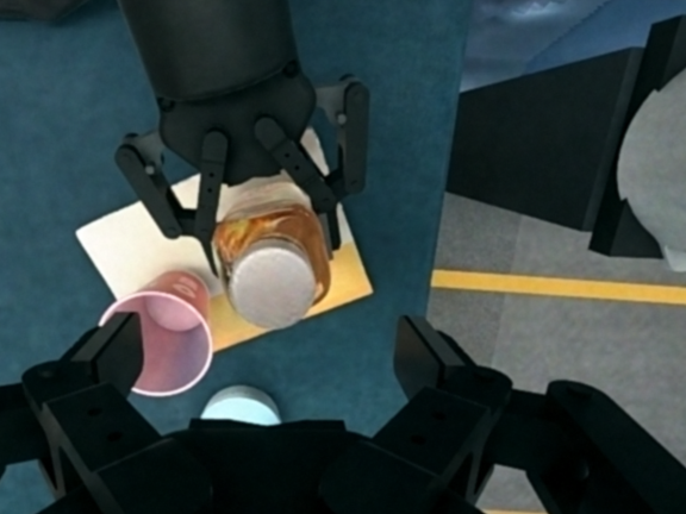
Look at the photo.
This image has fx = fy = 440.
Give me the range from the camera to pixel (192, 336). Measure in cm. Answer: 34.7
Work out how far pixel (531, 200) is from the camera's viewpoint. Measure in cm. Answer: 49.5
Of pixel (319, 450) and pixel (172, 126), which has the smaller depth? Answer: pixel (319, 450)
